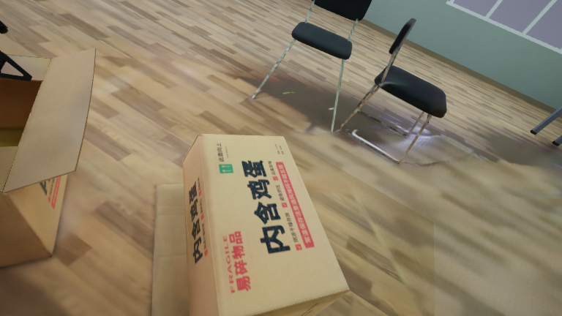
Taking depth into account, what's the distance between the brown cardboard box seen at <214, 249> and the chair seen at <352, 11>?
[A] 0.2 meters
[B] 0.4 meters
[C] 1.8 meters
[D] 0.8 meters
Answer:
C
Taking depth into account, what's the distance between the spot at pixel <451, 274> and the spot at pixel <396, 148>?
[A] 0.3 meters
[B] 0.2 meters
[C] 0.9 meters
[D] 0.5 meters
Answer:
C
Taking depth into account, what's the distance between the spot at pixel <162, 80> and the spot at pixel <415, 210>?
[A] 0.8 meters
[B] 1.7 meters
[C] 1.2 meters
[D] 0.6 meters
Answer:
B
Taking depth into account, what's the distance between the spot at pixel <236, 249> and the spot at pixel <149, 275>? No need to be exact.
Answer:
0.4 meters
The spot at pixel <415, 210> is how far from the camera?
[A] 1.4 meters
[B] 2.1 meters
Answer:
A
Going by depth from the camera, is the brown cardboard box seen at <214, 249> the nearer one relative to the spot at pixel <451, 274>?
[A] Yes
[B] No
Answer:
A
Along the viewing direction, how far away is the spot at pixel <223, 102>?
[A] 2.9 meters
[B] 1.6 meters
Answer:
B
